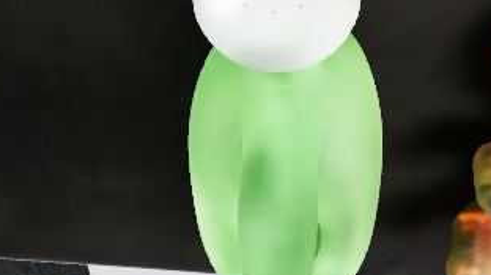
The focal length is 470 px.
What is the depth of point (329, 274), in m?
0.167
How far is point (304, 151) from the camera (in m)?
0.119
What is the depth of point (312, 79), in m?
0.130
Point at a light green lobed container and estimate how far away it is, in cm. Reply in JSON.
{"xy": [277, 153], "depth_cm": 11.5}
